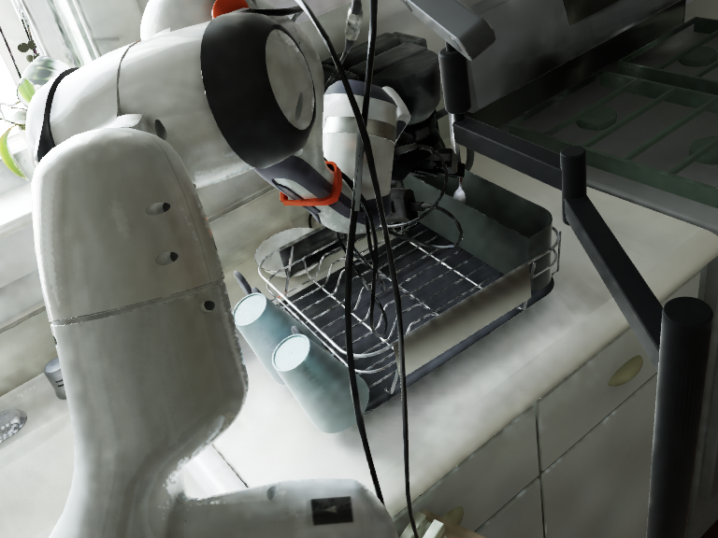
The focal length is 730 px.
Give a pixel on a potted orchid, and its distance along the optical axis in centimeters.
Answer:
(38, 68), 101.5 centimeters

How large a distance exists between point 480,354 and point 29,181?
77.7 cm

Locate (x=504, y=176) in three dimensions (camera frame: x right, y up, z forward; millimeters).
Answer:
(288, 182, 1442)

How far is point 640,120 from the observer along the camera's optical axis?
1508mm

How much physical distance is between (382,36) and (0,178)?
693 mm

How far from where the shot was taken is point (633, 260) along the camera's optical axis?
1.16 meters

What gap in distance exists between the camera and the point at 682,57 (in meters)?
1.64

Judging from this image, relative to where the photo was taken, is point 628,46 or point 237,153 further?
point 628,46

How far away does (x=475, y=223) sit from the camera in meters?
1.10

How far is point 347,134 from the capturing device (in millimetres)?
850

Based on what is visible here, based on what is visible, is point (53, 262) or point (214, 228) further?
point (214, 228)

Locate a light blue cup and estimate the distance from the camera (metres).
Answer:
(319, 394), 0.904 metres

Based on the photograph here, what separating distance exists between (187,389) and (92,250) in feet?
0.32

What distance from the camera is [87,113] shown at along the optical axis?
1.605ft

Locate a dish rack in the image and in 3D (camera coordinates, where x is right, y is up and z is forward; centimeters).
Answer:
(467, 314), at (14.7, -6.1, 98.6)

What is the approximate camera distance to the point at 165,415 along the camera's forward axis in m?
0.42

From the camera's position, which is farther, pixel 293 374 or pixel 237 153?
pixel 293 374

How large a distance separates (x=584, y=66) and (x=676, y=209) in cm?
59.5

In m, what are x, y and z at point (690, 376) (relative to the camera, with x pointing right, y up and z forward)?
(0.232, -0.076, 0.511)

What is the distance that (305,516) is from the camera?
17.70 inches
